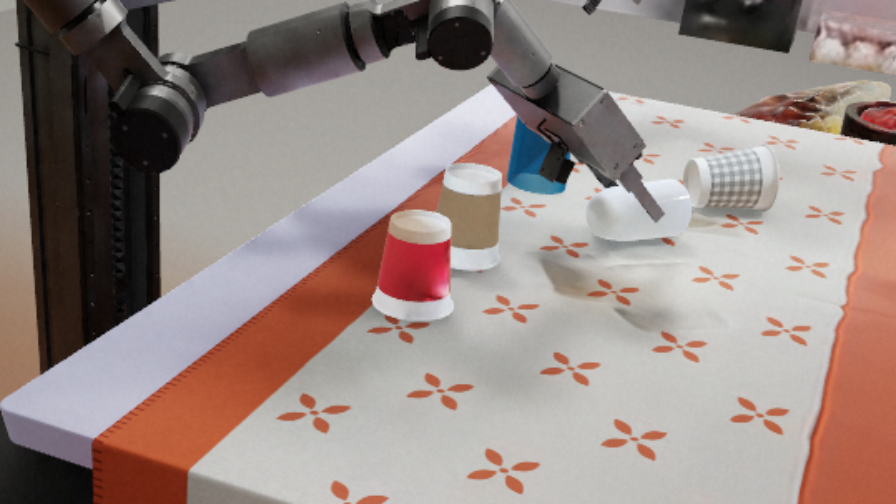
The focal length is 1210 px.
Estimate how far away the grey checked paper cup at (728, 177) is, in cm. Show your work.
Real size: about 10.6 cm
Endpoints: (683, 177), (779, 177)
Apparent size = 779 - 683 = 96 px
Depth = focal length * real size / apparent size = 1210 * 10.6 / 96 = 133.6 cm
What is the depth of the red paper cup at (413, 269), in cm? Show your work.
Real size: about 10.0 cm
Endpoints: (413, 210), (413, 320)
Apparent size = 320 - 210 = 110 px
Depth = focal length * real size / apparent size = 1210 * 10.0 / 110 = 110.0 cm
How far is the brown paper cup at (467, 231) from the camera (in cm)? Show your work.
Real size: about 10.5 cm
Endpoints: (467, 269), (469, 163)
Apparent size = sqrt((469 - 467)^2 + (269 - 163)^2) = 106 px
Depth = focal length * real size / apparent size = 1210 * 10.5 / 106 = 119.9 cm
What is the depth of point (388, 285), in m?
1.05
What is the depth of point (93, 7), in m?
1.01
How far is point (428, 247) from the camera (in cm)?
102.4
